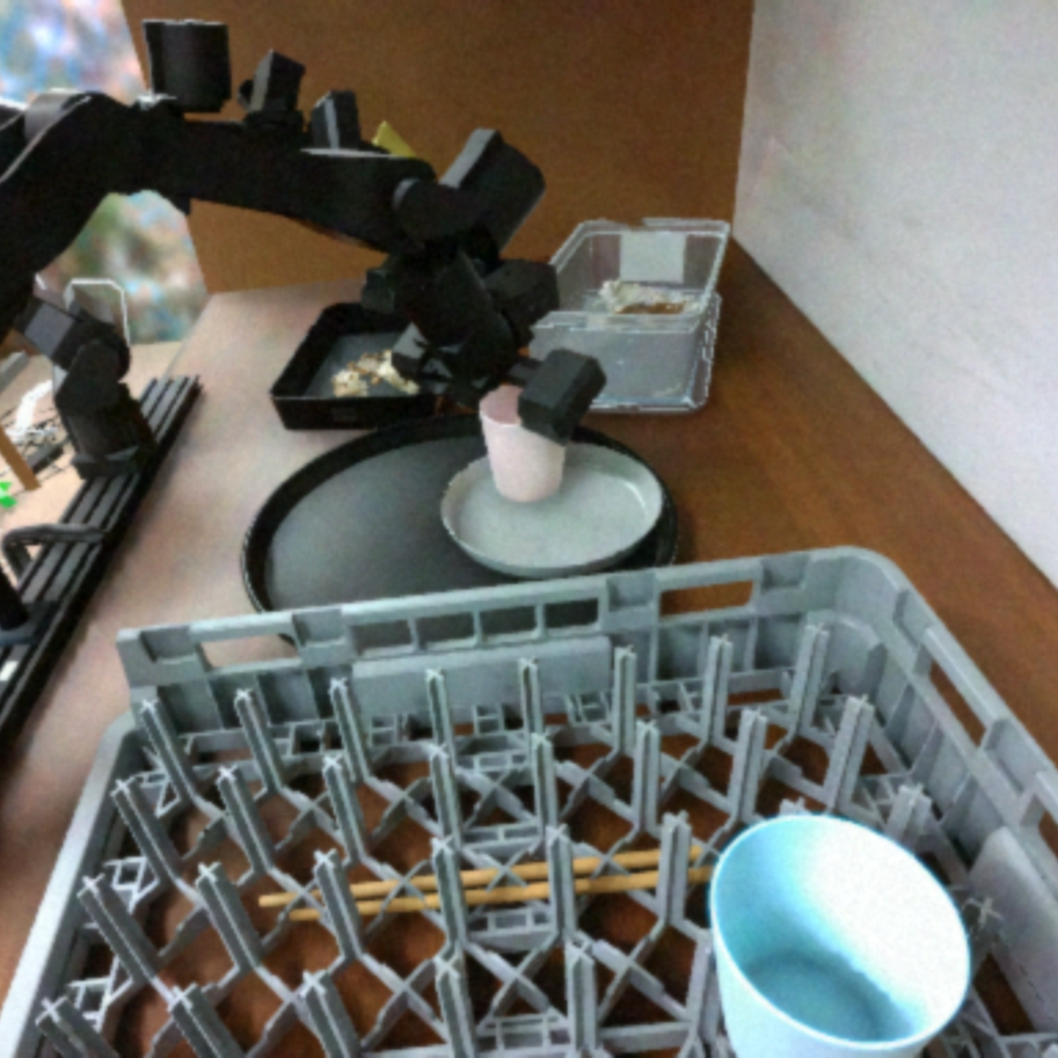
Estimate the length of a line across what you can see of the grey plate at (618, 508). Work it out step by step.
Real size ≈ 18.2 cm
Opposite edges: (449, 530), (661, 493)
Size in pixels = √((661 - 449)² + (530 - 493)²) = 215 px
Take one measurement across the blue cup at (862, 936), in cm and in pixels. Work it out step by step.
Real size ≈ 8.2 cm
Opposite edges: (714, 936), (967, 936)
Size in pixels = 967 - 714 = 253 px
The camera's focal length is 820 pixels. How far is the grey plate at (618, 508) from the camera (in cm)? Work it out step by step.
Distance = focal length · real size / size in pixels = 820 · 18.2 / 215 = 69.4 cm
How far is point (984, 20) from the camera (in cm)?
61.1
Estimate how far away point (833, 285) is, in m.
0.914
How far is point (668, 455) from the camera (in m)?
0.780
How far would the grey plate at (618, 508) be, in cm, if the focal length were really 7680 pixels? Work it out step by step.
Distance = focal length · real size / size in pixels = 7680 · 18.2 / 215 = 650.1 cm
